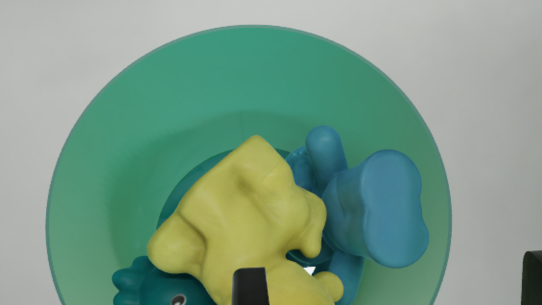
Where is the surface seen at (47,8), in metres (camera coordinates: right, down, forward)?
(-0.121, -0.078, 0.399)

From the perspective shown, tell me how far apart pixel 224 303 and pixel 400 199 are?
0.077 m

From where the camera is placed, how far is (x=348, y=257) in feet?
0.998

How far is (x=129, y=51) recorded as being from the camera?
0.390m

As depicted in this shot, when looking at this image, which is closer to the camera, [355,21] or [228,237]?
[228,237]

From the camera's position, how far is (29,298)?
1.153 ft

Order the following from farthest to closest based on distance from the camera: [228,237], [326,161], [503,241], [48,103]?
[48,103] → [503,241] → [326,161] → [228,237]

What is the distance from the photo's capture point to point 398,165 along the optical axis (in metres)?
0.285

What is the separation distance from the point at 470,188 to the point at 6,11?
26.2 centimetres

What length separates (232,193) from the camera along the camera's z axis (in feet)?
0.930

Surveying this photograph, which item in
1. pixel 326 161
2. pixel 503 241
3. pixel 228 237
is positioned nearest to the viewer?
pixel 228 237

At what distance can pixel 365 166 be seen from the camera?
279 millimetres

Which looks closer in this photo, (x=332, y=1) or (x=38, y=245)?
(x=38, y=245)

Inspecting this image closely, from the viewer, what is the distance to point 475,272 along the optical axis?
1.152ft

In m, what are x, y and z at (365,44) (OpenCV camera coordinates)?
(0.049, -0.057, 0.388)

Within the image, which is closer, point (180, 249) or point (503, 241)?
point (180, 249)

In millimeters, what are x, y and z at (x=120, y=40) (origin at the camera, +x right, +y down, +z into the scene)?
(-80, -59, 392)

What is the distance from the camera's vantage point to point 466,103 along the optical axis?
377 millimetres

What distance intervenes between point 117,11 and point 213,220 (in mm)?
169

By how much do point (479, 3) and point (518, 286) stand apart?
0.150 m

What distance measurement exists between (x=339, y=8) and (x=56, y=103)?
157mm

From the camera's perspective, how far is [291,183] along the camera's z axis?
291 millimetres

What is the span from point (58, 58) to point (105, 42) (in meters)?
0.026
